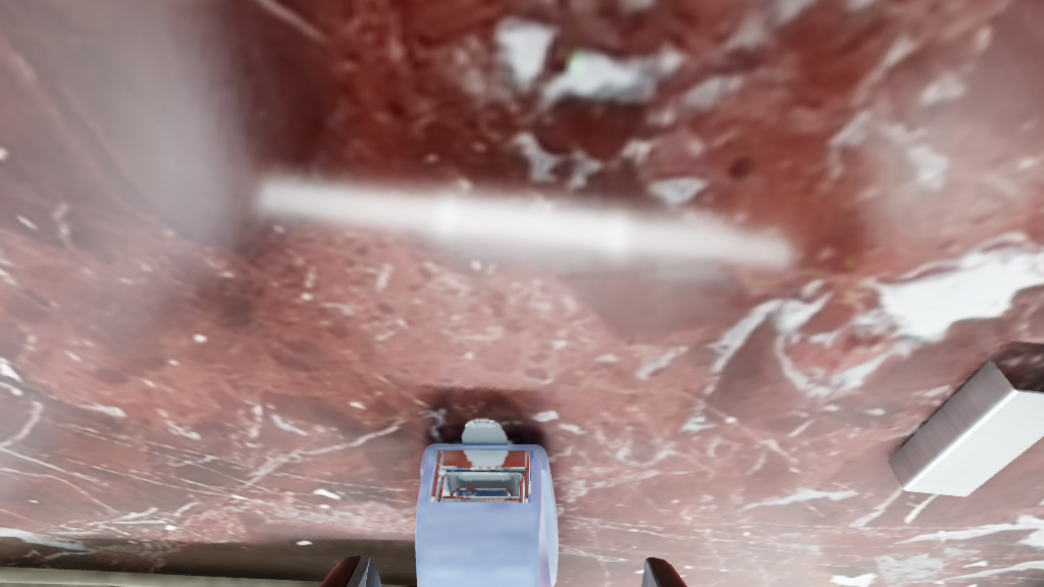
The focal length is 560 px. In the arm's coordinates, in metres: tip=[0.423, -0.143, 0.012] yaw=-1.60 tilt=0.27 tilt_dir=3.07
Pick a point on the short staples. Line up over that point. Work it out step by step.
Short staples: at (978, 450)
Spot straight below the gripper: (505, 546)
Error right in the image ≈ 0.079 m
Error up in the image ≈ 0.018 m
Image right, in the arm's axes = (cos(yaw), sin(yaw)) = (cos(-1.60), sin(-1.60)) = (-0.029, -1.000)
Image up, in the arm's axes = (-sin(yaw), cos(yaw)) = (1.000, -0.029)
Move = error right × image right + error up × image up = 0.079 × (-0.029, -1.000) + 0.018 × (1.000, -0.029) = (0.016, -0.080) m
New position = tip + move = (0.423, -0.143) + (0.016, -0.080) = (0.439, -0.223) m
Distance to move = √(0.016² + (-0.080)²) = 0.082 m
Lined up to begin with (within 0.02 m)? 0.082 ≥ 0.02, so no
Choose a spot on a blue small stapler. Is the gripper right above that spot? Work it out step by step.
Blue small stapler: at (481, 494)
Spot straight below the gripper: (505, 546)
Error right in the image ≈ -0.004 m
Error up in the image ≈ 0.007 m
Image right, in the arm's axes = (cos(yaw), sin(yaw)) = (cos(-1.60), sin(-1.60)) = (-0.029, -1.000)
Image up, in the arm's axes = (-sin(yaw), cos(yaw)) = (1.000, -0.029)
Move = error right × image right + error up × image up = -0.004 × (-0.029, -1.000) + 0.007 × (1.000, -0.029) = (0.007, 0.004) m
New position = tip + move = (0.423, -0.143) + (0.007, 0.004) = (0.430, -0.139) m
Distance to move = √(0.007² + 0.004²) = 0.008 m
Lined up (within 0.02 m)? 0.008 < 0.02, so yes
